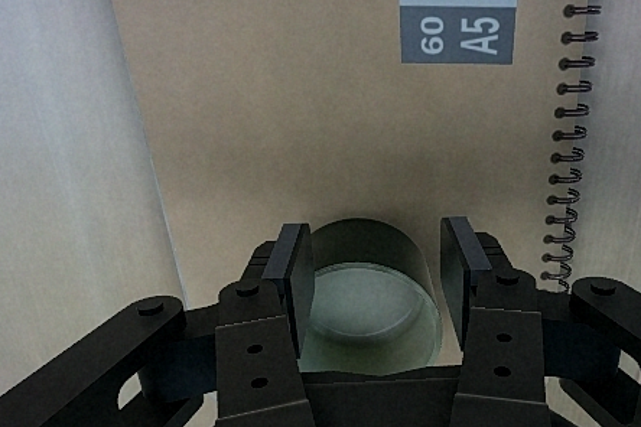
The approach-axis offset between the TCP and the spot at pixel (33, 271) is 6.3 cm.
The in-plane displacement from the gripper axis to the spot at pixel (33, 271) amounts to 13.8 cm left and 3.3 cm down.
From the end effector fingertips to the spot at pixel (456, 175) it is 6.0 cm.
